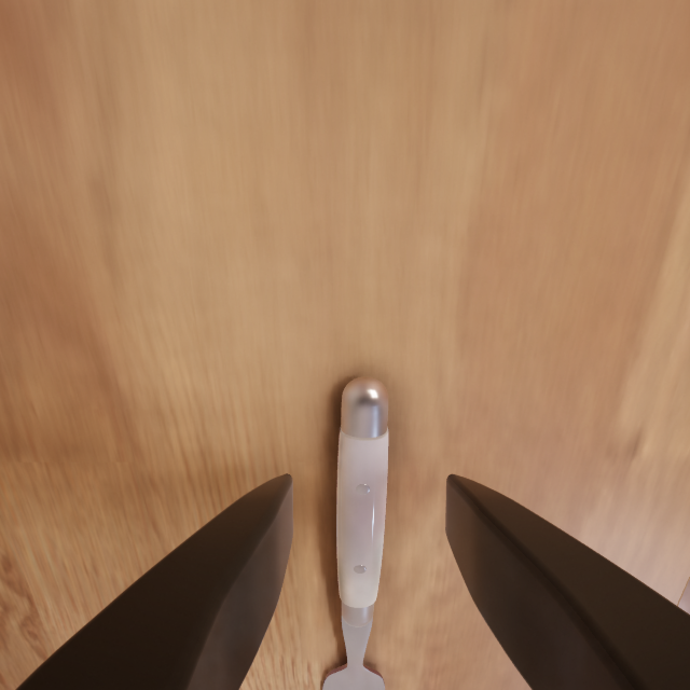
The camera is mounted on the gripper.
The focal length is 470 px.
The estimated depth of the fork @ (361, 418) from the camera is 0.132m.
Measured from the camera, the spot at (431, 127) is 0.110m away.
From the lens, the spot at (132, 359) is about 0.136m away.
